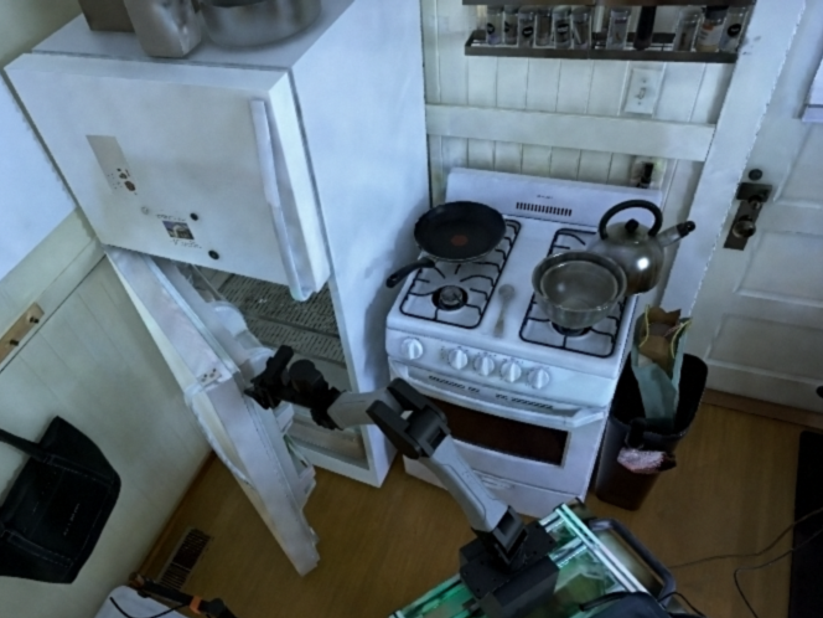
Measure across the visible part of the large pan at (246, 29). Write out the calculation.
Physical size ≈ 21.9 cm
Edge pixels: (205, 24), (313, 24)
Apparent size = 313 - 205 = 108 px
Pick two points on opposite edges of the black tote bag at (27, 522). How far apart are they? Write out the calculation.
Physical size ≈ 39.9 cm
Edge pixels: (26, 579), (30, 440)
Apparent size = √((30 - 26)² + (579 - 440)²) = 139 px
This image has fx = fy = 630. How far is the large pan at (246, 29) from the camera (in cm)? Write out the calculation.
Depth = focal length · physical size / apparent size = 630 · 21.9 / 108 = 127.8 cm
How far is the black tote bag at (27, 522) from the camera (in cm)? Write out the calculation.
Depth = focal length · physical size / apparent size = 630 · 39.9 / 139 = 180.8 cm
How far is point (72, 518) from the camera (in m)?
1.850
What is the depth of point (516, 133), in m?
1.850
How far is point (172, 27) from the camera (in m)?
1.242
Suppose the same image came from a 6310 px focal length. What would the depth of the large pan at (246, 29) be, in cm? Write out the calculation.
Depth = focal length · physical size / apparent size = 6310 · 21.9 / 108 = 1279.5 cm
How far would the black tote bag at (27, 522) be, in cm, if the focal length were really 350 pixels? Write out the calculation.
Depth = focal length · physical size / apparent size = 350 · 39.9 / 139 = 100.5 cm
